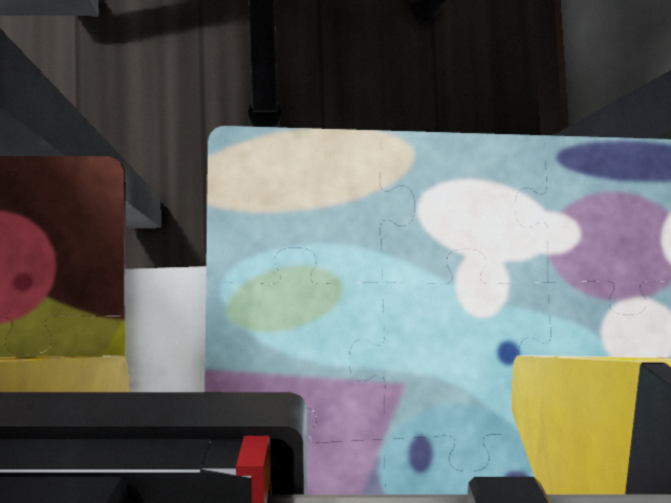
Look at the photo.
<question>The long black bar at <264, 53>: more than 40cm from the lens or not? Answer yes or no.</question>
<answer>Yes.</answer>
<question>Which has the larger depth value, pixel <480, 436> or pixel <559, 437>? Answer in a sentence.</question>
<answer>Pixel <480, 436> is the more distant one.</answer>
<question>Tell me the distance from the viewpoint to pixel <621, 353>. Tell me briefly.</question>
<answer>Approximately 20.2cm.</answer>
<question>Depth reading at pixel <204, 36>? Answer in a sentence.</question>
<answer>It's about 94.3cm away.</answer>
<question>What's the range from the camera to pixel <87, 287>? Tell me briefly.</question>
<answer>18.4cm from the camera.</answer>
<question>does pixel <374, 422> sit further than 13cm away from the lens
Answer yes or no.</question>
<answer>Yes.</answer>
